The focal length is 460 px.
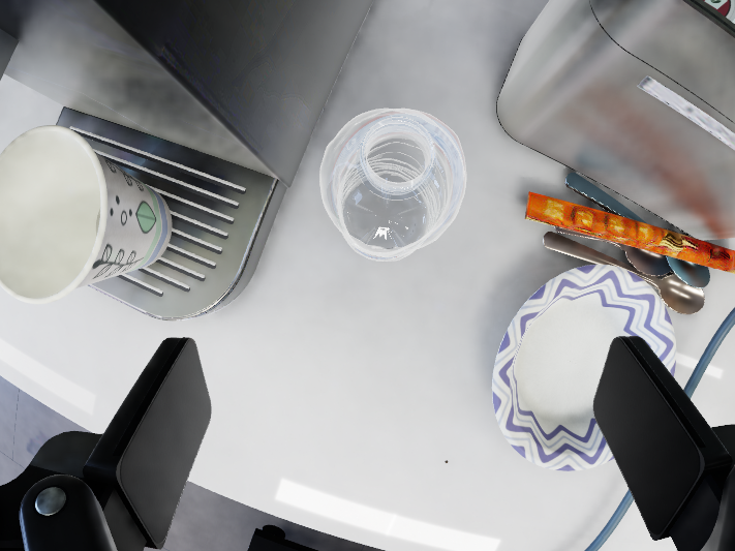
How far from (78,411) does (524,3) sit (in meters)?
0.526

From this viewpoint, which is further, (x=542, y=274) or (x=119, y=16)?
(x=542, y=274)

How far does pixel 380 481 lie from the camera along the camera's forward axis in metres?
0.336

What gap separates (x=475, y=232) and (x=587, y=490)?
0.792ft

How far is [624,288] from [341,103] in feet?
0.827

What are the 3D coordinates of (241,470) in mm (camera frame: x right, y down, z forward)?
(-101, 156, 338)

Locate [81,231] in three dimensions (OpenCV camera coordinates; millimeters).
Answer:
(-195, -30, 272)

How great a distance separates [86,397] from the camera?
0.340 meters

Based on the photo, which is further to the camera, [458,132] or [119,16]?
[458,132]

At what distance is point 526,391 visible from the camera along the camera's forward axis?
0.331 meters

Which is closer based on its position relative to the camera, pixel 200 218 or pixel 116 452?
pixel 116 452

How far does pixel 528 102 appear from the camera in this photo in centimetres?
27.2

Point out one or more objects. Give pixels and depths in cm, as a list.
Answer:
- white patterned paper cup (34, 186): 21.8 cm
- orange packet (681, 246): 30.3 cm
- spoon (603, 200): 31.7 cm
- clear plastic water bottle (383, 192): 15.5 cm

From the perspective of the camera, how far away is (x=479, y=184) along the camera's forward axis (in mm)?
334

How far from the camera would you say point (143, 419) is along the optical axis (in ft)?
0.211

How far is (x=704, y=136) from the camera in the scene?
19.2cm

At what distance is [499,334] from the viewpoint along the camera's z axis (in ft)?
1.096

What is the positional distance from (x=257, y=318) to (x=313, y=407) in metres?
0.079
